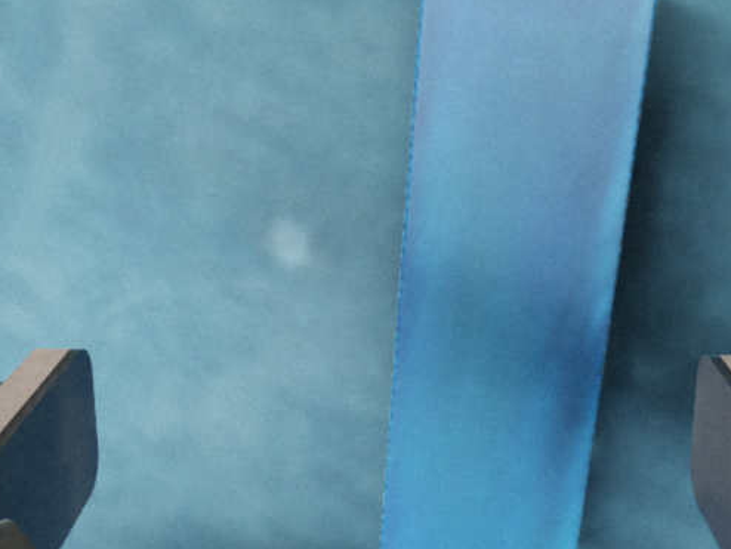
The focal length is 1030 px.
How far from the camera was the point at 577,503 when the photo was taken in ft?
0.875

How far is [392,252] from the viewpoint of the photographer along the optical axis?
29.8cm

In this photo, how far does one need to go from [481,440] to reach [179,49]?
5.41 inches

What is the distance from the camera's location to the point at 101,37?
11.63 inches

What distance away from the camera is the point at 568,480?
265 millimetres

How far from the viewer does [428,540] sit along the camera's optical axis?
0.279m

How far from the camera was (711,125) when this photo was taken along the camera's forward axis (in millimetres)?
270

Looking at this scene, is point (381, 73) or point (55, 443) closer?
point (55, 443)

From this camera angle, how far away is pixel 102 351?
0.327m

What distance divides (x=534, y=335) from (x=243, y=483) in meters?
0.121

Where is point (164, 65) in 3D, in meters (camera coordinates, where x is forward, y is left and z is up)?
(0.294, 0.058, 0.060)

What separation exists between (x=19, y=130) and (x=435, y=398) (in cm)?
15.0

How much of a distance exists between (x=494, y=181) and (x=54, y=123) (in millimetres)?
140

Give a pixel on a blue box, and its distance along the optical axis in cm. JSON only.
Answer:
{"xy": [481, 147], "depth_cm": 24.4}

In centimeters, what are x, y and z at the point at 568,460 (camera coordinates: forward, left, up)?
(26.4, -5.1, -4.7)

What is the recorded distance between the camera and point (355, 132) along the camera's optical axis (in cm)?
28.9
